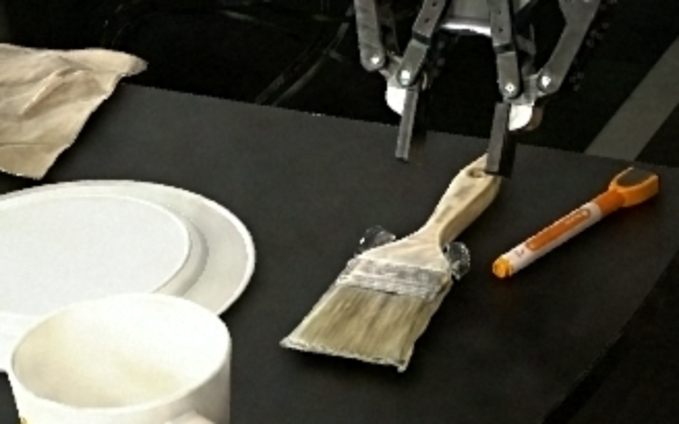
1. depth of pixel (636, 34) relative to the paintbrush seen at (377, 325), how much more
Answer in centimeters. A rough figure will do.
192cm
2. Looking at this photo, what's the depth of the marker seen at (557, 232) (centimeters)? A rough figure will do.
136cm
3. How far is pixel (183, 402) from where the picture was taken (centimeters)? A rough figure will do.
110cm
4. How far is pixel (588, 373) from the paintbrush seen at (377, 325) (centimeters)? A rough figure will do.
10cm
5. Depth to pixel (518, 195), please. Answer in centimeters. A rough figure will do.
141cm
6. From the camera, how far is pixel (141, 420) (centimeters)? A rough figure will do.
110cm
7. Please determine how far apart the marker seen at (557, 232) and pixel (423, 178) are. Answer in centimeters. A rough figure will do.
11cm
